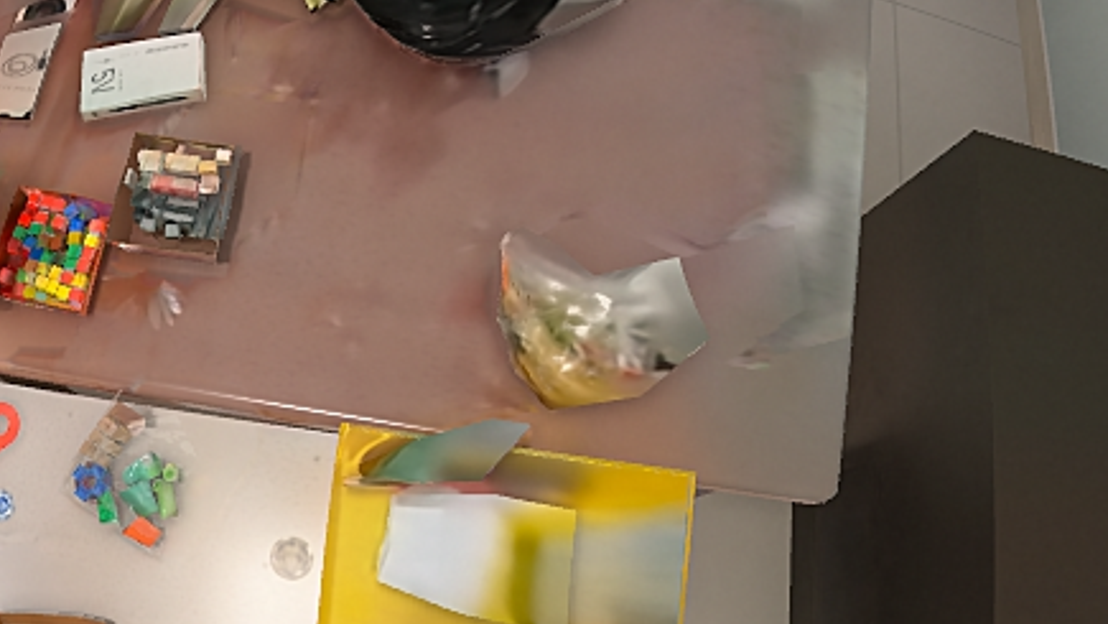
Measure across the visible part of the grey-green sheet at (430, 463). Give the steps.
Real size ~ 13.2 cm
Opposite edges: (379, 478), (516, 441)
Size in pixels = sqrt((516 - 379)**2 + (478 - 441)**2) = 142 px
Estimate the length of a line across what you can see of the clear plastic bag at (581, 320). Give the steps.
Real size ~ 23.2 cm
Opposite edges: (498, 315), (705, 329)
Size in pixels = sqrt((705 - 498)**2 + (329 - 315)**2) = 207 px
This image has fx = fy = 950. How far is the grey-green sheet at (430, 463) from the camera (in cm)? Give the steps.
Distance from the camera = focal length * real size / size in pixels = 950 * 13.2 / 142 = 88.3 cm
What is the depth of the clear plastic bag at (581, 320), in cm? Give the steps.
Distance from the camera = focal length * real size / size in pixels = 950 * 23.2 / 207 = 106.5 cm
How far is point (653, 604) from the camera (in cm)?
90.3
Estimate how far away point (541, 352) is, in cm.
103.4
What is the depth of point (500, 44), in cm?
106.4
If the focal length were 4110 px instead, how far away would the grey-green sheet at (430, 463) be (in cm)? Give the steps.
Distance from the camera = focal length * real size / size in pixels = 4110 * 13.2 / 142 = 382.1 cm
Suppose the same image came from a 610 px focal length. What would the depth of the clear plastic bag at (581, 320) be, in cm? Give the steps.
Distance from the camera = focal length * real size / size in pixels = 610 * 23.2 / 207 = 68.4 cm
